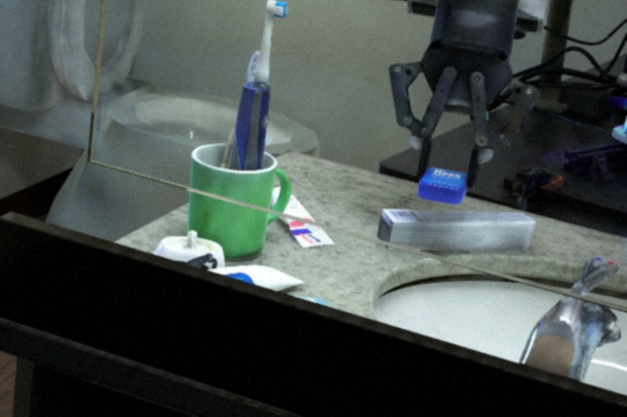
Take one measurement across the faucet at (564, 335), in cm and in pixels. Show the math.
Physical size ≈ 3.7 cm
Edges: (534, 326), (586, 342)
Apparent size = sqrt((586 - 534)^2 + (342 - 326)^2) = 54 px
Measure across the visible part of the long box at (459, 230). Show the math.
Physical size ≈ 15.0 cm
Edges: (378, 228), (533, 233)
Apparent size = sqrt((533 - 378)^2 + (233 - 228)^2) = 155 px
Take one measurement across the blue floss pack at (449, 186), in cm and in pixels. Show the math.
Physical size ≈ 4.4 cm
Edges: (419, 181), (467, 190)
Apparent size = sqrt((467 - 419)^2 + (190 - 181)^2) = 49 px
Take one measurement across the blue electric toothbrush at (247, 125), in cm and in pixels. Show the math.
Physical size ≈ 2.7 cm
Edges: (235, 124), (266, 129)
Apparent size = sqrt((266 - 235)^2 + (129 - 124)^2) = 31 px
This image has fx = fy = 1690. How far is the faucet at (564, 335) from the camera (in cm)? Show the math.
Distance from the camera = focal length * physical size / apparent size = 1690 * 3.7 / 54 = 115.8 cm
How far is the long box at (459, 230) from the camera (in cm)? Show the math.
Distance from the camera = focal length * physical size / apparent size = 1690 * 15.0 / 155 = 163.5 cm
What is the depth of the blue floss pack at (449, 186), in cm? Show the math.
Distance from the camera = focal length * physical size / apparent size = 1690 * 4.4 / 49 = 151.8 cm
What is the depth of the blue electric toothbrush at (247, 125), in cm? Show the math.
Distance from the camera = focal length * physical size / apparent size = 1690 * 2.7 / 31 = 147.2 cm
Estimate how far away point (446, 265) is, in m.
1.565
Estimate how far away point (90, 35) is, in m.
3.456
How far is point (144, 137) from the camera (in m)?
3.328
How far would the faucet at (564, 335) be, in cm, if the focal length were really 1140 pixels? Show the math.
Distance from the camera = focal length * physical size / apparent size = 1140 * 3.7 / 54 = 78.1 cm
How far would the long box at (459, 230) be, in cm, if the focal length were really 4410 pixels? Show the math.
Distance from the camera = focal length * physical size / apparent size = 4410 * 15.0 / 155 = 426.8 cm
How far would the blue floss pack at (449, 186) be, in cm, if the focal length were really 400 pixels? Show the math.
Distance from the camera = focal length * physical size / apparent size = 400 * 4.4 / 49 = 35.9 cm
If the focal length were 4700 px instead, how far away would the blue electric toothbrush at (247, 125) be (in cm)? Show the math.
Distance from the camera = focal length * physical size / apparent size = 4700 * 2.7 / 31 = 409.4 cm
